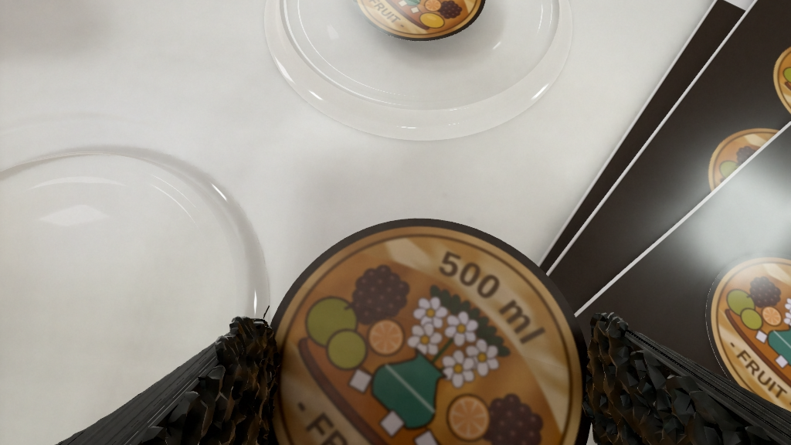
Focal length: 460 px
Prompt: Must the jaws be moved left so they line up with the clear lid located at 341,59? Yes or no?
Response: yes

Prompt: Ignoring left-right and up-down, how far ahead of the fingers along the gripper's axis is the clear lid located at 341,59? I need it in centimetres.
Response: In the gripper's forward direction, the gap from the tips to the clear lid located at 341,59 measures 15.3 centimetres.

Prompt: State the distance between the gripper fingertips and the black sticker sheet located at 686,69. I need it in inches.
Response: The distance from the fingertips to the black sticker sheet located at 686,69 is 8.1 inches.

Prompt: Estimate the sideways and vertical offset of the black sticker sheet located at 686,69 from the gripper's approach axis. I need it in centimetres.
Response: Aligning the claw with the black sticker sheet located at 686,69 in the tool frame takes 13.0 centimetres to the right and 2.2 centimetres up.

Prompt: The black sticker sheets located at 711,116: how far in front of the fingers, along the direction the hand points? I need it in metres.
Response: Counting only the direction the gripper points, the black sticker sheets located at 711,116 is ahead of the jaw tips by 0.134 metres.

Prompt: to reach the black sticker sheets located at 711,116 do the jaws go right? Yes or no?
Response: yes

